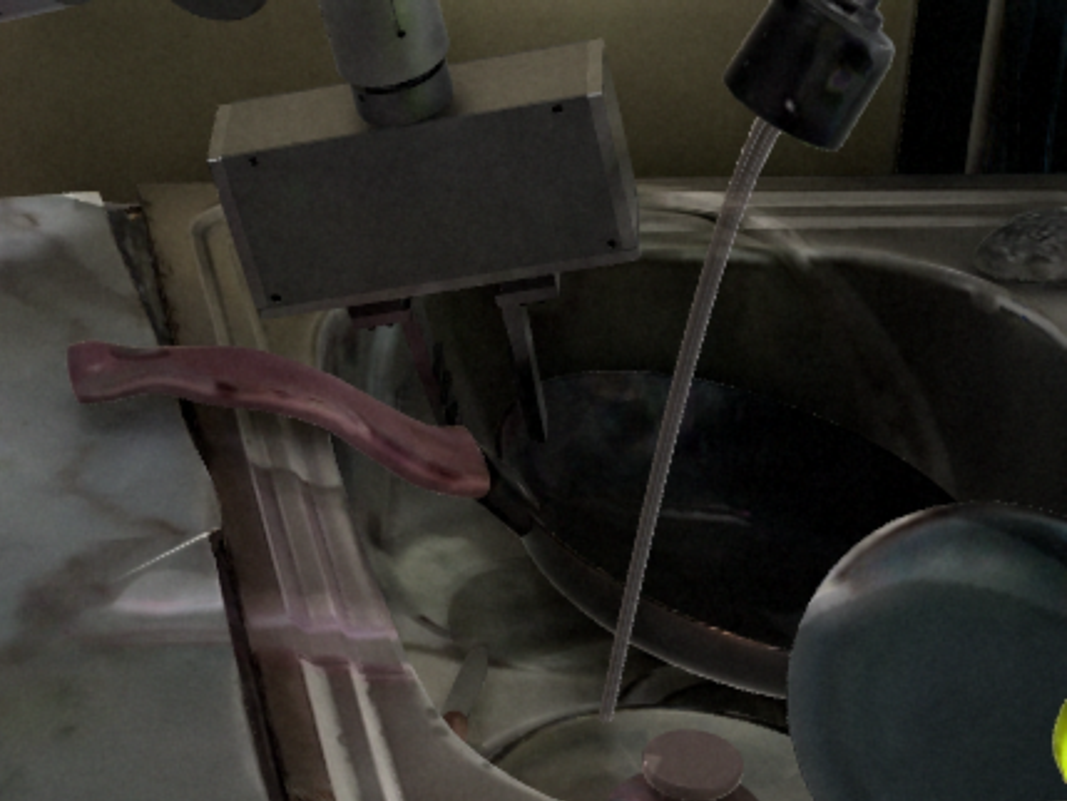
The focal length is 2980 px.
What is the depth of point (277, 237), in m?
1.24
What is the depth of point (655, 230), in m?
1.42
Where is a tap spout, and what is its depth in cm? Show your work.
Position in the image: (797, 78)
Edge pixels: (756, 21), (872, 91)
Size in pixels = sqrt((872 - 756)**2 + (91 - 21)**2) = 135 px
Actual size ~ 4.9 cm
Depth = focal length * actual size / size in pixels = 2980 * 4.9 / 135 = 108.2 cm
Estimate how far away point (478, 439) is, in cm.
143.2
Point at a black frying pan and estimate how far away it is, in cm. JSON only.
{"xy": [598, 518], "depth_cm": 136.4}
